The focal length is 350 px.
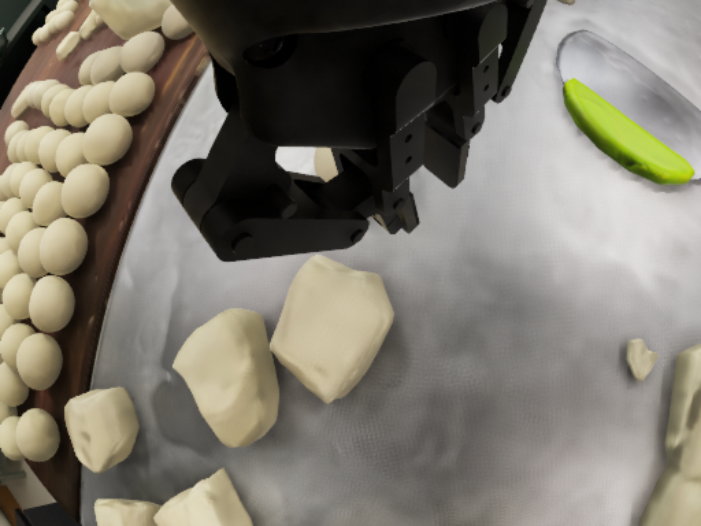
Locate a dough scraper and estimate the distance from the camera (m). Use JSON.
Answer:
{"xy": [633, 92], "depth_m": 0.187}

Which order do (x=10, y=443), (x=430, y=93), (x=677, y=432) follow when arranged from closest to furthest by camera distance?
(x=430, y=93)
(x=677, y=432)
(x=10, y=443)

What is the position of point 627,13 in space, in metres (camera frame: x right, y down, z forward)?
(0.267, -0.241, 0.204)

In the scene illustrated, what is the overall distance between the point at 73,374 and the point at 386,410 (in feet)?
1.025

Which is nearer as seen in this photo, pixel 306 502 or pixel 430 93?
pixel 430 93

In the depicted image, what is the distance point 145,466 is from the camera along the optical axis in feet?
0.727

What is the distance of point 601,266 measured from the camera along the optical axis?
6.95 inches

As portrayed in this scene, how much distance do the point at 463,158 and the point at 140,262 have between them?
0.262 meters

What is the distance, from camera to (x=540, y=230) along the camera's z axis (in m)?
0.192

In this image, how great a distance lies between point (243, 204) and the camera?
0.235 feet

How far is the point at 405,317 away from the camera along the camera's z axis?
20.1 centimetres

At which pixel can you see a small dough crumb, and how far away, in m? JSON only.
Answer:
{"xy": [641, 365], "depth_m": 0.149}

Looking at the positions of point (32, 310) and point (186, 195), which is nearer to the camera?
point (186, 195)

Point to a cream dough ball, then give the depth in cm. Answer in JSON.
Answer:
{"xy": [152, 45], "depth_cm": 32.1}

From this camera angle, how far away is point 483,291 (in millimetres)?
193

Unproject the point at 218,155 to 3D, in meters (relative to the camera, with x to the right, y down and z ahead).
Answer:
(-0.027, -0.022, 0.067)

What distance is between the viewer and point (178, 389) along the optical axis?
0.749 ft

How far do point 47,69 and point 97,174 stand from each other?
61.2 centimetres

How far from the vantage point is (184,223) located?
0.850 ft

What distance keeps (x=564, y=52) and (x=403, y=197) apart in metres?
0.226
